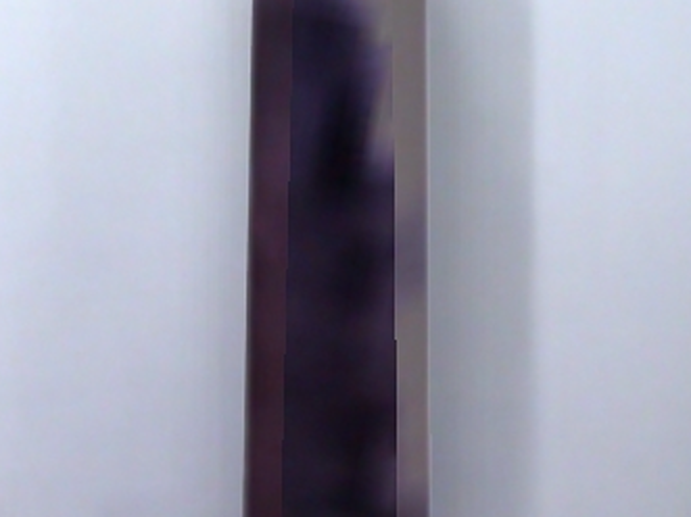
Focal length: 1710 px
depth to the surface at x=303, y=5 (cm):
10
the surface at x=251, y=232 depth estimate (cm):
11
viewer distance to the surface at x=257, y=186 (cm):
11
